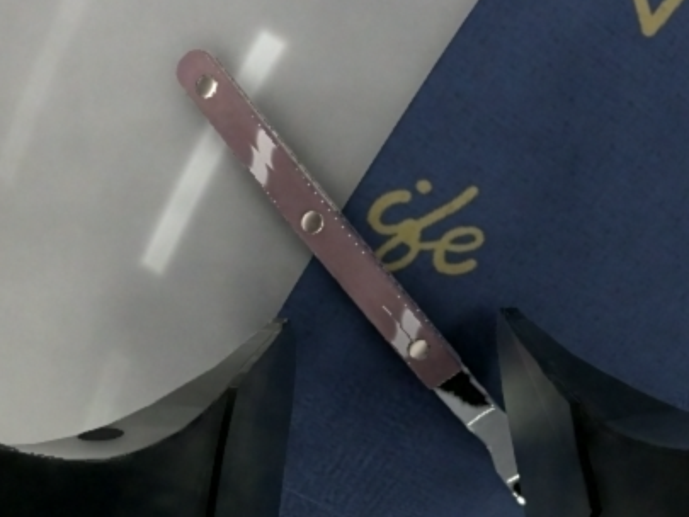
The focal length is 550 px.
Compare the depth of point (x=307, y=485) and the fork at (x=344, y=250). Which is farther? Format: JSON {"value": "point (x=307, y=485)"}
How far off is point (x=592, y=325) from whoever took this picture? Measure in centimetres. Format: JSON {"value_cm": 15.5}
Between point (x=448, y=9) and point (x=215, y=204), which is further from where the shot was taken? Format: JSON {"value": "point (x=215, y=204)"}
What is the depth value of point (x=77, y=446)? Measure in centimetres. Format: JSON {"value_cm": 6.7}
